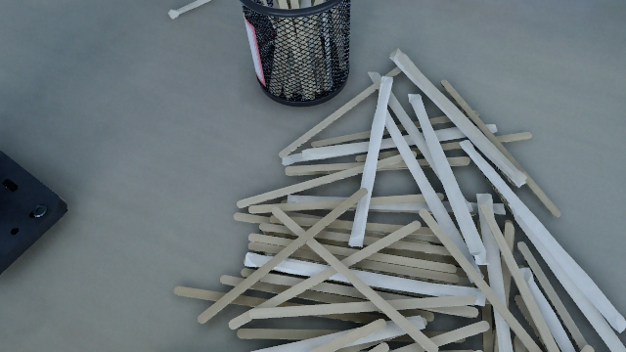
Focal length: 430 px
Q: How far away does the black mesh pen cup at [259, 11] sit from the point where this was shot? Measure in centimetres. No need to be exact. Use a full sentence.
A: The black mesh pen cup at [259, 11] sits 28 centimetres from the camera.
Q: how far apart the wrapped stir stick at [402, 67] and the wooden stir stick at [287, 149]
Measure in centimetres. No need to be exact. Use a full sentence.
A: Measured in 3D, the distance from the wrapped stir stick at [402, 67] to the wooden stir stick at [287, 149] is 12 centimetres.
Q: Depth estimate for the wooden stir stick at [287, 149], please. Measure in centimetres. No need to be exact. Use a full sentence.
A: The depth of the wooden stir stick at [287, 149] is 33 centimetres.
Q: Estimate the camera's range to the spot at [264, 128]. Measure in centimetres. No need to be exact. Tell me briefly.
A: The depth of the spot at [264, 128] is 35 centimetres.
Q: Less than 71 centimetres between the lens and the spot at [494, 222]? Reply YES or NO.
A: YES
